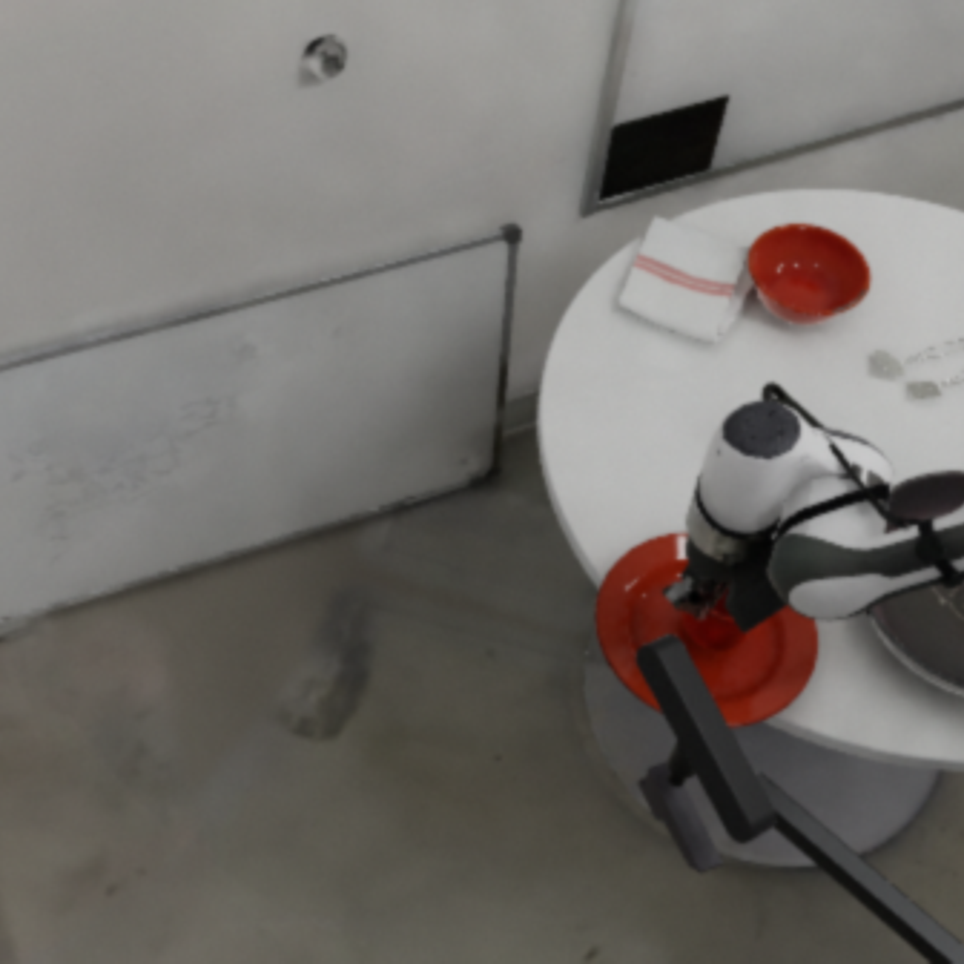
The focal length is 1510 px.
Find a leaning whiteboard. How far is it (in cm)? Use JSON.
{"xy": [30, 463], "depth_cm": 234.6}
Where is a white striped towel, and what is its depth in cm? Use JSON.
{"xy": [695, 288], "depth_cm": 209.1}
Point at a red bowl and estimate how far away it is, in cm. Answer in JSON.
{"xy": [793, 268], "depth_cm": 213.1}
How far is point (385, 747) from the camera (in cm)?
248.4
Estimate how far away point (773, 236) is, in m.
2.102
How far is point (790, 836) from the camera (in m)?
1.295
